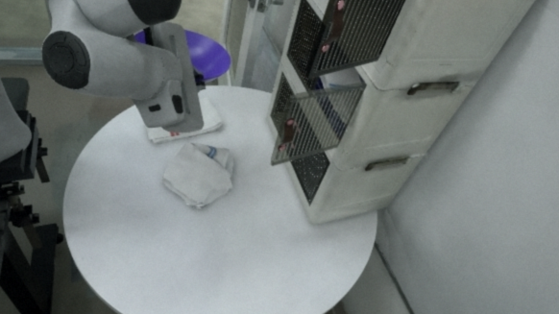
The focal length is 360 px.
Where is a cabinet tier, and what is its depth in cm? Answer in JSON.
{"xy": [399, 131], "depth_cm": 89.1}
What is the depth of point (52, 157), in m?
1.776
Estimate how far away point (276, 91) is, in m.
1.232
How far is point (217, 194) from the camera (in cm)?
106.0
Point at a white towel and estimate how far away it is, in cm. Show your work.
Location: (206, 182)
Edges: (181, 197), (225, 147)
Span in pixels = √((225 - 181)² + (197 - 147)²) = 67 px
Real span ≈ 19.4 cm
Distance from the camera = focal length · real span / span in pixels = 360 · 19.4 / 67 = 104.2 cm
